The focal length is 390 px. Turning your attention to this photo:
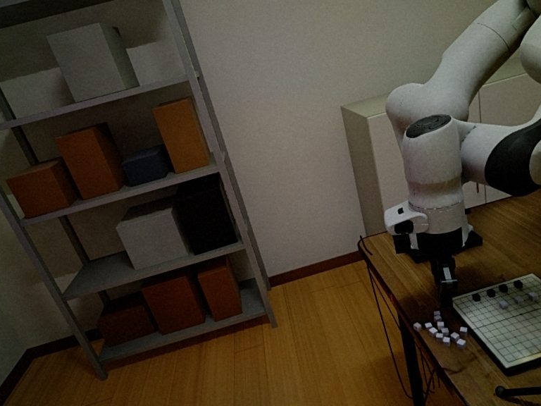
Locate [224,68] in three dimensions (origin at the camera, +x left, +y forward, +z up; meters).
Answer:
(0.224, 1.928, 0.661)

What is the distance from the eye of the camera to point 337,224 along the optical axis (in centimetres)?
227.3

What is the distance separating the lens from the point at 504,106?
1.632 metres

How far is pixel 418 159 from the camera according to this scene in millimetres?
577

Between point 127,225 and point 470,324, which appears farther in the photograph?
point 127,225

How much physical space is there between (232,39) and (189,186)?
743 millimetres

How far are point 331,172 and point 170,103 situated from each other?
93.9 cm

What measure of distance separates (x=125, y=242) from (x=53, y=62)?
35.27 inches

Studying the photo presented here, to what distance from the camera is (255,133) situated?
2.049m

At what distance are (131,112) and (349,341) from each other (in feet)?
5.001

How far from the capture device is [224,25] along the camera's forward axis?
1861 millimetres

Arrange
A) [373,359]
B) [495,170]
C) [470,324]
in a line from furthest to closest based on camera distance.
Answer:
[373,359]
[470,324]
[495,170]

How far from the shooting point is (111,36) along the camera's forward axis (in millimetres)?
1648

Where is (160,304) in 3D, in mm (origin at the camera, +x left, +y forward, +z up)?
(543, 1976, -505)

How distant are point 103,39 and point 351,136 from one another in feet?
3.849

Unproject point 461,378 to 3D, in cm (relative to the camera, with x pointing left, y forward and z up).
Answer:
(-30.9, 60.5, -28.3)

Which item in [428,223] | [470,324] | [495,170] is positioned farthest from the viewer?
[470,324]

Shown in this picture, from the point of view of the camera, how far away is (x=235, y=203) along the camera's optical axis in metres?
1.759

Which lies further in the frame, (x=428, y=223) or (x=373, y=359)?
(x=373, y=359)

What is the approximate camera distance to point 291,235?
2.270 metres

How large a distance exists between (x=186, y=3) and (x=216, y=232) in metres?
1.070

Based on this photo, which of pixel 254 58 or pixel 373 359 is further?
pixel 254 58

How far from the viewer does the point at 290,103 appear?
201.1cm
